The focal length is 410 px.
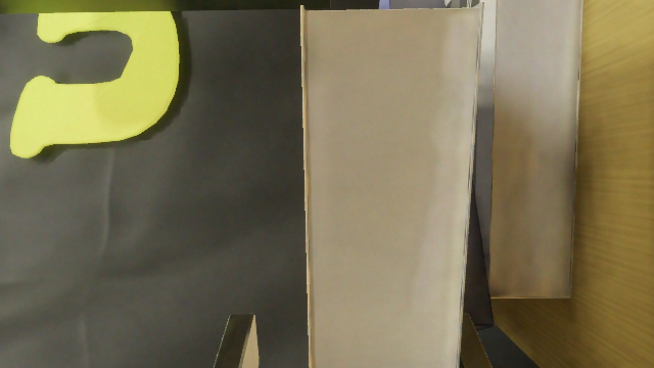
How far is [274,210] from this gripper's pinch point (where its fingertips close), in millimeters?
545

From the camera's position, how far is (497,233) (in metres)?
0.184

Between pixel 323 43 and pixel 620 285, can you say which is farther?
pixel 620 285

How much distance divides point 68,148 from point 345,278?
0.824 metres

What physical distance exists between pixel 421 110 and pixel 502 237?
112 millimetres

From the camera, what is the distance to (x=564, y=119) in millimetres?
179

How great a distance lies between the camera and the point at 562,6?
175mm

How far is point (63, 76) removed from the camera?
82.4 centimetres

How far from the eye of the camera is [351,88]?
0.097m

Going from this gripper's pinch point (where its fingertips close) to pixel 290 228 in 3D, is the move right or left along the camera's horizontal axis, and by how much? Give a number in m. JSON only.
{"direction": "left", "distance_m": 0.067}

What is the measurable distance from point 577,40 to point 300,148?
1.772 ft

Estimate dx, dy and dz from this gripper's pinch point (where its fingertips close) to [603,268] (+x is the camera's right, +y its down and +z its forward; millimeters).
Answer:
(103, -15, 19)

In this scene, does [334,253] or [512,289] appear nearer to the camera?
[334,253]

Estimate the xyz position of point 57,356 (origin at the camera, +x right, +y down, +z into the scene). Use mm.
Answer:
(-444, 284, 675)

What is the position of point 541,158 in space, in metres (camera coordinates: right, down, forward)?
(0.095, -0.011, 0.181)

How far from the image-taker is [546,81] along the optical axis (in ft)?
0.585

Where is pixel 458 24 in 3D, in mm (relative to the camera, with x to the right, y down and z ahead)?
(30, -36, 93)

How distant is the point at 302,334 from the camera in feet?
2.075

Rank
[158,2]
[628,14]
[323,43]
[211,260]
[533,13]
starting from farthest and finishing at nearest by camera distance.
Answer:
1. [211,260]
2. [158,2]
3. [533,13]
4. [628,14]
5. [323,43]

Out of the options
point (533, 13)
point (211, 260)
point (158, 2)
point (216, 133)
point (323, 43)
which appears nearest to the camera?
point (323, 43)

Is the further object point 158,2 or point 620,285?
point 158,2

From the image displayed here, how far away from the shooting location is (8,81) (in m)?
0.827

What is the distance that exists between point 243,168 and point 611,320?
0.605 meters

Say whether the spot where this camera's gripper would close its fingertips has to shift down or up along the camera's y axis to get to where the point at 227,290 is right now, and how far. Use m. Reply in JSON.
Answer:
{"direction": "down", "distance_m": 0.121}

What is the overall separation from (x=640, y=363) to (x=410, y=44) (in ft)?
0.459

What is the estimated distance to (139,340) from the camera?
65.1 centimetres

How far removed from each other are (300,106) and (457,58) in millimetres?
628
